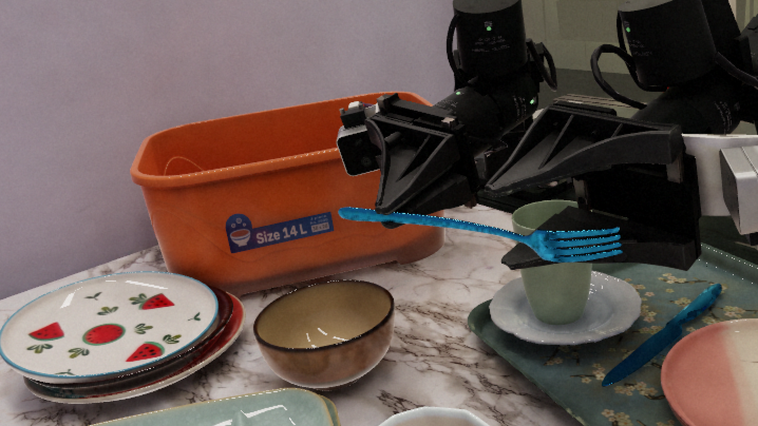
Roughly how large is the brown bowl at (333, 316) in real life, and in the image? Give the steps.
True size: about 12.2 cm
Edge pixels: (263, 357), (394, 313)
Size in the image = sqrt((394 - 263)^2 + (357 - 313)^2) = 138 px
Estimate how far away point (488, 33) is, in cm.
59.3
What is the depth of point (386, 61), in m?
1.363
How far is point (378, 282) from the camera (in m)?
0.887
